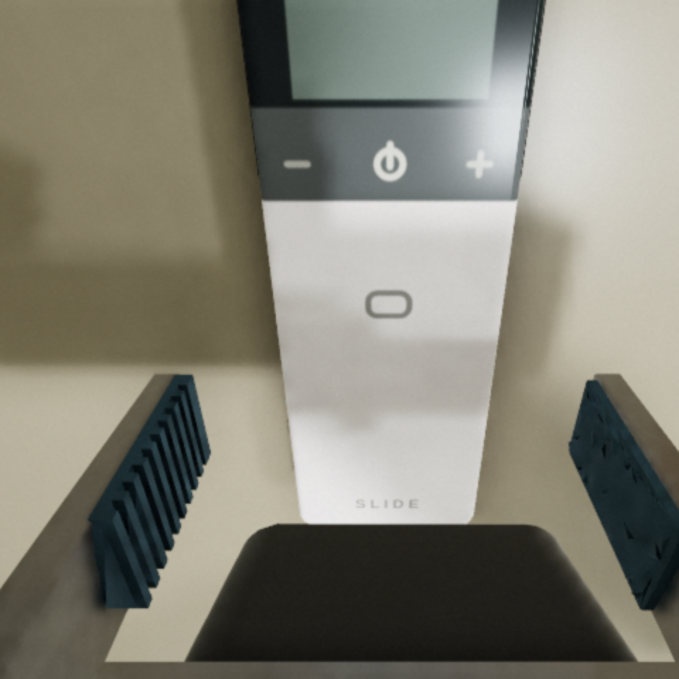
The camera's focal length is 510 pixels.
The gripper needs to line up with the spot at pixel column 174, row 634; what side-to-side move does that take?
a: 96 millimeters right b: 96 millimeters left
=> b
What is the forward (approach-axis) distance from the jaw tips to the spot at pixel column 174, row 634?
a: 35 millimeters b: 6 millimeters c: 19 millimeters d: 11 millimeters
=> a
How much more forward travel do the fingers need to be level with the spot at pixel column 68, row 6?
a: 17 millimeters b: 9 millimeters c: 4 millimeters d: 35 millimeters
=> d
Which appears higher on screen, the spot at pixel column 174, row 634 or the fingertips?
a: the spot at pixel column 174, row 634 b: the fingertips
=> b
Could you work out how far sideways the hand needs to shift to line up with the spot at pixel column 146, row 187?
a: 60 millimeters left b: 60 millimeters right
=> a
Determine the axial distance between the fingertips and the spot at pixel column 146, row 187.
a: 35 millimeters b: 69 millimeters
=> a
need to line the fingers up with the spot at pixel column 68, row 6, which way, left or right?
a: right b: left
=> b
